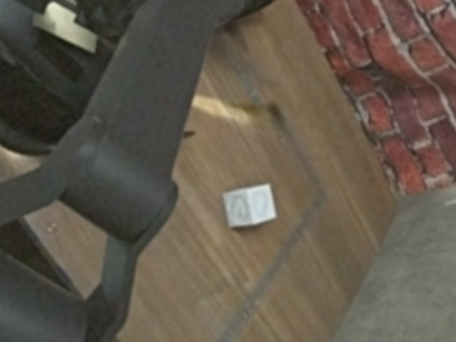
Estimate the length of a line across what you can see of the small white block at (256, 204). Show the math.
Real size ≈ 7.3 cm
Edges: (226, 210), (273, 201)
Apparent size = √((273 − 226)² + (210 − 201)²) = 48 px
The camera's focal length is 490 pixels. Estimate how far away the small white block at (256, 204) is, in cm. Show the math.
Distance from the camera = focal length × real size / apparent size = 490 × 7.3 / 48 = 74.5 cm
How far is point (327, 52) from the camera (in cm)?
107.6
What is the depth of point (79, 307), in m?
0.205
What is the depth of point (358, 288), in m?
0.943
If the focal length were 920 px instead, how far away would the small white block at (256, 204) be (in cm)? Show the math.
Distance from the camera = focal length × real size / apparent size = 920 × 7.3 / 48 = 139.9 cm
